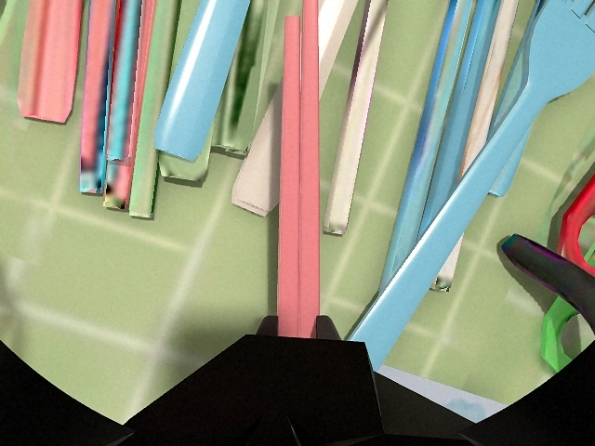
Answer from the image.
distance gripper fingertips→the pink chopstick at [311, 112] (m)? 0.053 metres
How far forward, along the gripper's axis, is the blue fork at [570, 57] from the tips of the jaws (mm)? 75 millimetres
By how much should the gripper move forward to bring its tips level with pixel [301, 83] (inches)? 0.8 inches
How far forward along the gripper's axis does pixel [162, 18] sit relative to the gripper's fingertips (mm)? 54 millimetres
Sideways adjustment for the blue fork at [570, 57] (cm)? Right 8.3 centimetres
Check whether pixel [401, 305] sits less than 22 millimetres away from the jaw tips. No
